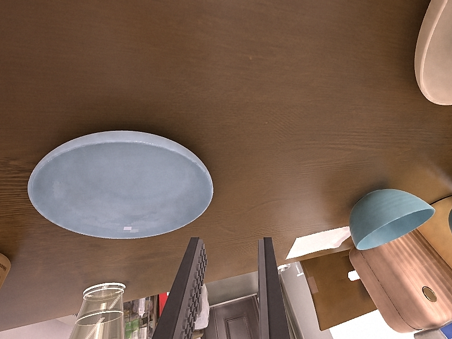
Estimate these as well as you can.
<question>how far from the white paper tissue located at x=316, y=242 are the gripper tips right now</question>
<answer>44.9 centimetres</answer>
<question>Distance, please: fingertips to the blue bowl located at x=371, y=215.</question>
<answer>30.5 centimetres</answer>
<question>remaining TCP advance to the blue dish located at x=134, y=169?</question>
<answer>8.9 centimetres</answer>
